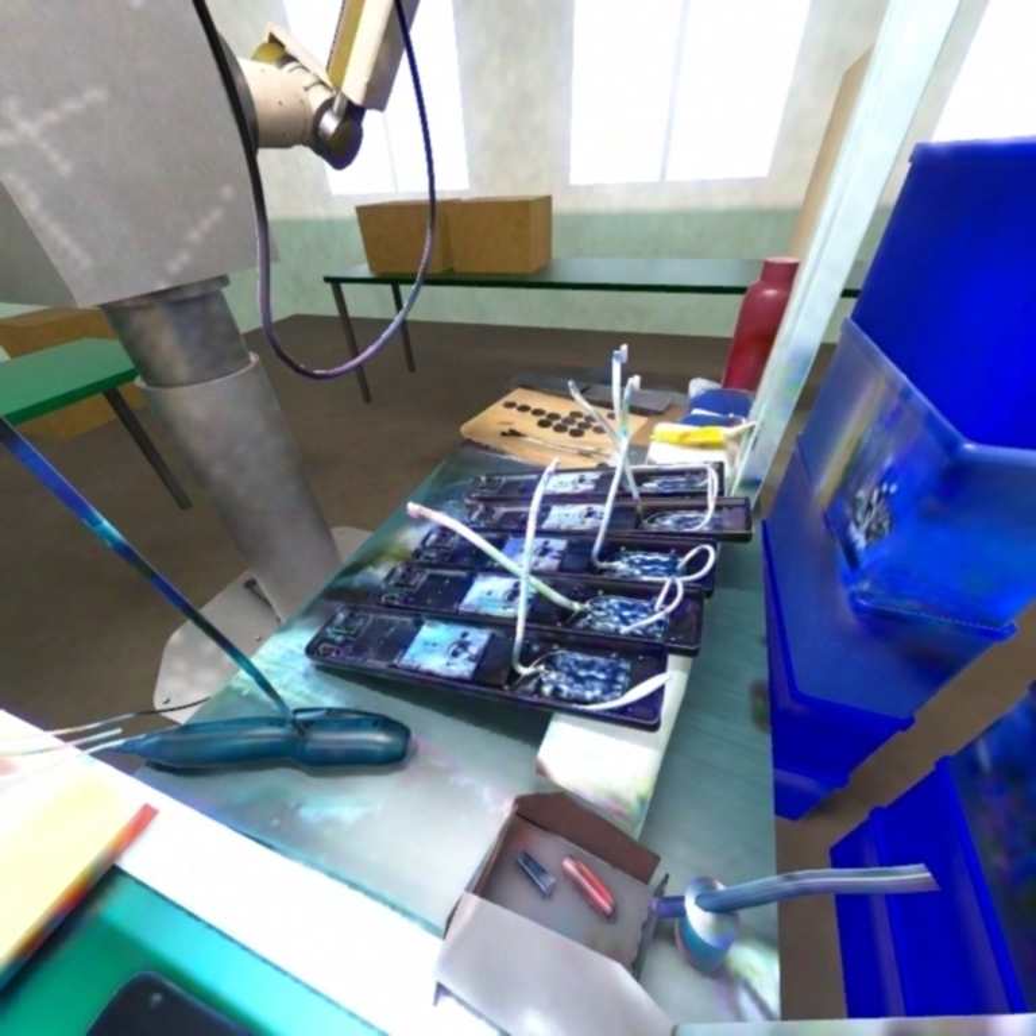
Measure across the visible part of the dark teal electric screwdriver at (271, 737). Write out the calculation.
Actual size: about 24.5 cm
Edge pixels: (141, 737), (411, 737)
Size in the image = 411 - 141 = 270 px
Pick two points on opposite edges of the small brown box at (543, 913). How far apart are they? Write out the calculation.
Actual size: about 13.4 cm
Edge pixels: (450, 913), (657, 913)
Size in the image = 657 - 450 = 207 px
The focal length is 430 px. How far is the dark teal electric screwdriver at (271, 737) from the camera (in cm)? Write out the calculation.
Depth = focal length * actual size / size in the image = 430 * 24.5 / 270 = 39.0 cm
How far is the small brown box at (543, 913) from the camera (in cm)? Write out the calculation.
Depth = focal length * actual size / size in the image = 430 * 13.4 / 207 = 27.8 cm
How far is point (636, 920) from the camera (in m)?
0.302
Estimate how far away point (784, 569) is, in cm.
86.2
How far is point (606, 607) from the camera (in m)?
0.429
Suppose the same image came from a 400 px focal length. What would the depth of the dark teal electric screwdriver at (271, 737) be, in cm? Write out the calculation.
Depth = focal length * actual size / size in the image = 400 * 24.5 / 270 = 36.3 cm
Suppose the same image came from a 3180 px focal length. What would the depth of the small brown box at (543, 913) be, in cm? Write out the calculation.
Depth = focal length * actual size / size in the image = 3180 * 13.4 / 207 = 205.9 cm
